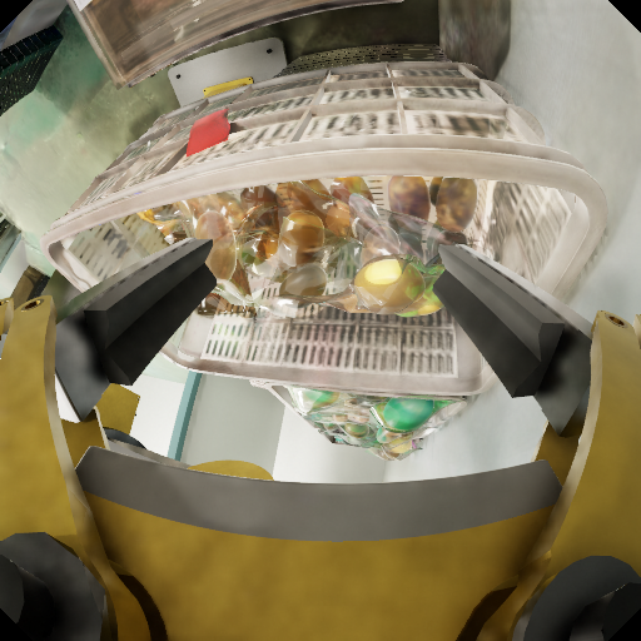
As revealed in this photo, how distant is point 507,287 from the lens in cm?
6.7

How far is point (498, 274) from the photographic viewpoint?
77 mm

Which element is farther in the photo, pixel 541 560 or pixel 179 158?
pixel 179 158

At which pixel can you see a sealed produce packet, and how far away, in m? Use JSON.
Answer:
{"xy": [382, 278], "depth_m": 0.346}

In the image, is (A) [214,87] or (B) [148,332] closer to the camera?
(B) [148,332]

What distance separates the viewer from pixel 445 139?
143mm

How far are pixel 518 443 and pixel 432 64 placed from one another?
0.501m

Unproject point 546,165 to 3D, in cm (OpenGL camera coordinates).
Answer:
(12.5, 8.5, -11.4)

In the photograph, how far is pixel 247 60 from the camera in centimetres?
68.6

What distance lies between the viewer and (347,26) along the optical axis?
580mm

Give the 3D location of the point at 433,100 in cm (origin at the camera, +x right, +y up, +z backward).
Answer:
(9.6, 18.7, -19.1)

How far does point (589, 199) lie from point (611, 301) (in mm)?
86

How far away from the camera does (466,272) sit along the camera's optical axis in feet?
0.281

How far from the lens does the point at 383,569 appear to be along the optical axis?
0.57 inches

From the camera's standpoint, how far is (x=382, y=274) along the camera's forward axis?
0.345 meters

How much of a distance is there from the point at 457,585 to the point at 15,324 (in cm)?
6.8

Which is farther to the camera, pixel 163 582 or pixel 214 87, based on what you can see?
pixel 214 87

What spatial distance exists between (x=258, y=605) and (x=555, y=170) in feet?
0.650
